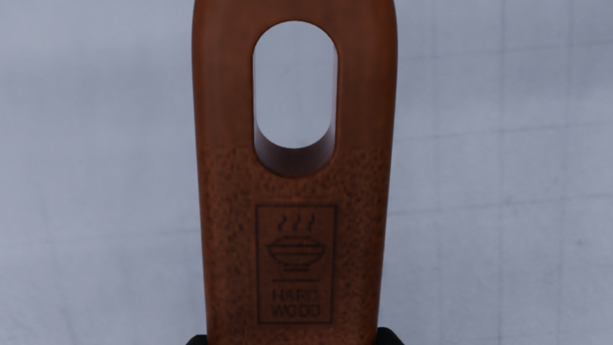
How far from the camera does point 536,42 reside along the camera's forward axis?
0.20m

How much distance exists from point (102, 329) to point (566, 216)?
14.9 cm

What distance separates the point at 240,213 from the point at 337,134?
0.65 inches

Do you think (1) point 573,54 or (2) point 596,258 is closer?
(1) point 573,54

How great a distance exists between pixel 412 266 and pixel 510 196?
0.04 m

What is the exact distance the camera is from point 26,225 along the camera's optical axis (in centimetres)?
21.4

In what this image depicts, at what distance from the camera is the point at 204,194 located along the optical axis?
9.2 centimetres

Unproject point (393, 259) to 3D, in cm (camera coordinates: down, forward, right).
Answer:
(2.7, 22.1, 2.7)

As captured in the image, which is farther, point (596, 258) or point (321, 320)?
point (596, 258)

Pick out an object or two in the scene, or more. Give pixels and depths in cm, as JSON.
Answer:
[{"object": "brown wooden rice paddle", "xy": [267, 260], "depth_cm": 9.6}]

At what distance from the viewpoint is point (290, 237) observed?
0.09 metres

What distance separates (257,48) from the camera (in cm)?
19.9

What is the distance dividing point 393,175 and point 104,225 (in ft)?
0.29

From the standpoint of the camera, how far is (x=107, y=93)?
0.662 feet

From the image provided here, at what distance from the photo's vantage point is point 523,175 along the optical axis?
0.701ft

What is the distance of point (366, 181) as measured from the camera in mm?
90

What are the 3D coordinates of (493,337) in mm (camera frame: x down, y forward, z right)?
(54, 231, 61)

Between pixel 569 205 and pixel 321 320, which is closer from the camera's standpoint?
pixel 321 320
